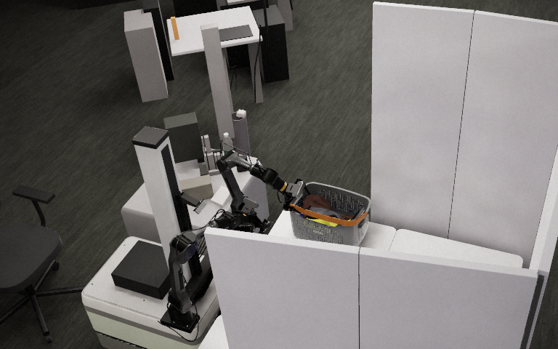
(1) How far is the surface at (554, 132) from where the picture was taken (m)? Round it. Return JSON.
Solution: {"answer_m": 2.6}
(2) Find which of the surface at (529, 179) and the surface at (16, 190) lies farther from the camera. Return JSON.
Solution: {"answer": "surface at (16, 190)"}
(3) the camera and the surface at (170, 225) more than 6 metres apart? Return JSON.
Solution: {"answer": false}
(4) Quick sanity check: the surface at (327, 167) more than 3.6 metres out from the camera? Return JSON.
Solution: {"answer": true}
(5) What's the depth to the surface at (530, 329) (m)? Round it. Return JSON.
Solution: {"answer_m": 1.5}
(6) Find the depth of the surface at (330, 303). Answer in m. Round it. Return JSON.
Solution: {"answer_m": 1.7}
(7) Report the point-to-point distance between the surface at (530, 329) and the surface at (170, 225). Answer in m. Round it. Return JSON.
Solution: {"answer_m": 1.7}
